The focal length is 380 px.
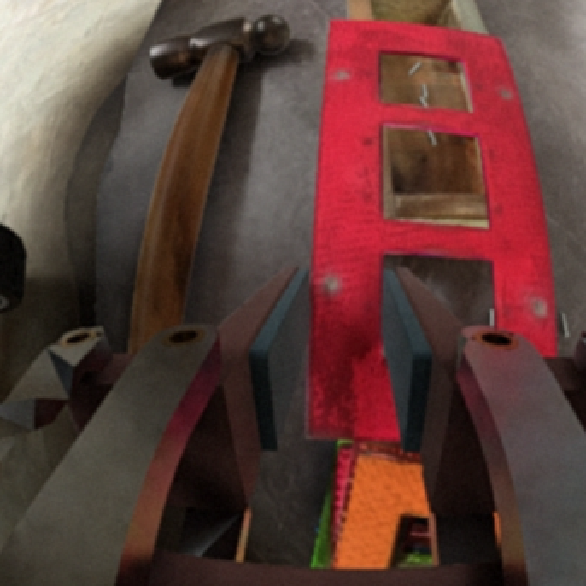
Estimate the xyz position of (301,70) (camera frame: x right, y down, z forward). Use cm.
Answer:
(0.1, -15.1, 22.8)

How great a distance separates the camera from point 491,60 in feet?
0.439

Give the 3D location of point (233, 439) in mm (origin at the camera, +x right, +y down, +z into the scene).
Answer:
(-8, 19, 47)

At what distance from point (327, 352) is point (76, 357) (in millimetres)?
78

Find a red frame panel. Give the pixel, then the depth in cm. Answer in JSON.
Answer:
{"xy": [356, 130], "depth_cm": 13.0}

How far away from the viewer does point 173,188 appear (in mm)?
190

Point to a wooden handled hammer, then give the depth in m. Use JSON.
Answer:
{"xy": [180, 57], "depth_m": 0.220}

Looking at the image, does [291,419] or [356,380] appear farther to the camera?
[291,419]

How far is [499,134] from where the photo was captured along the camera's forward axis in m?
0.123

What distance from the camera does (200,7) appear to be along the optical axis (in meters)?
0.264

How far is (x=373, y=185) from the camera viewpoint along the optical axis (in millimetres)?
123

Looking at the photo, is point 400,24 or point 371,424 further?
point 400,24

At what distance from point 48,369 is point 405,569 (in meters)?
0.049

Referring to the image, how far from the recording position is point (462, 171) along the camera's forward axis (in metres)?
0.186

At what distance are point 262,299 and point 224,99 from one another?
182 mm

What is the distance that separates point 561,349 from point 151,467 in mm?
212

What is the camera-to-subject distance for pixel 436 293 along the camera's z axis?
7.30 inches

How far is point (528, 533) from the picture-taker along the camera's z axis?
15mm

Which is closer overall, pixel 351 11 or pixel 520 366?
pixel 520 366
